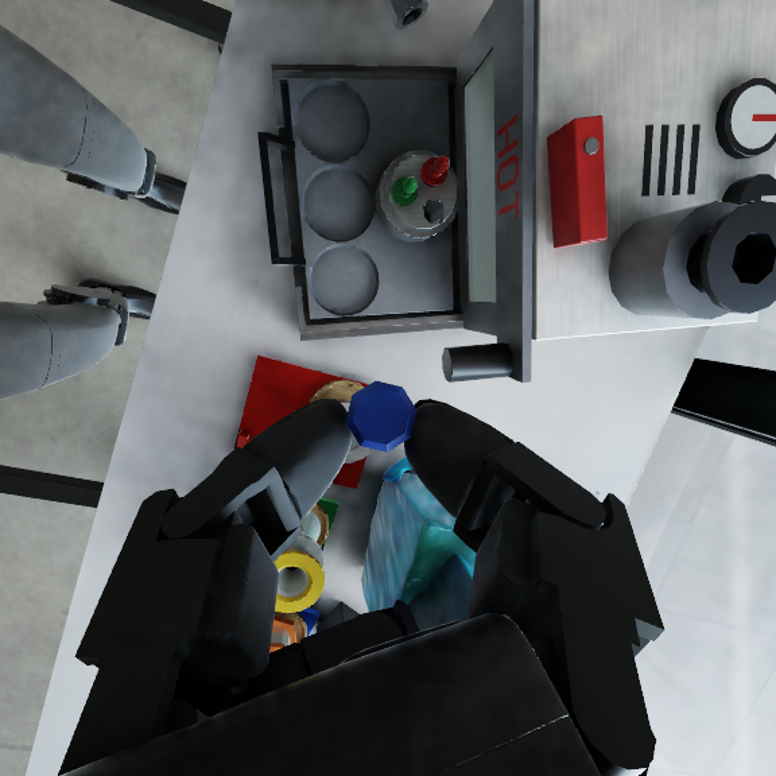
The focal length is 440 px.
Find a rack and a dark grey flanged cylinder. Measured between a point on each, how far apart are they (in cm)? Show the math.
Rack: at (361, 228), depth: about 26.9 cm
Dark grey flanged cylinder: at (668, 270), depth: about 17.6 cm
Offset across the image: about 13.8 cm
Depth offset = 26.9 - 17.6 = 9.3 cm
Straight-line distance = sqrt(offset across the image^2 + depth offset^2) = sqrt(13.8^2 + 9.3^2) = 16.6 cm
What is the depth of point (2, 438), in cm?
96.0
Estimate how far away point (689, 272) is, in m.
0.18
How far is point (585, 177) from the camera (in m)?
0.17
